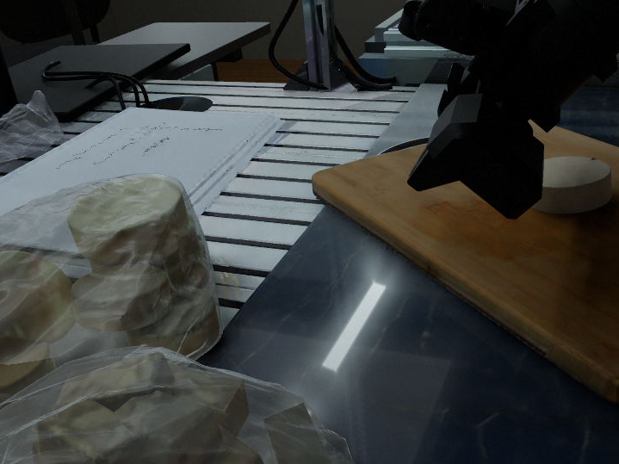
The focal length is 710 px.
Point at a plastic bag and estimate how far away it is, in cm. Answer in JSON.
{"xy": [19, 140], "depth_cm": 71.3}
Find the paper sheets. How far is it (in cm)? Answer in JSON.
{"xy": [238, 167], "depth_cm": 66.9}
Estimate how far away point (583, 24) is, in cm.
36.0
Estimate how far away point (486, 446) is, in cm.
33.0
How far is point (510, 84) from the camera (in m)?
0.39
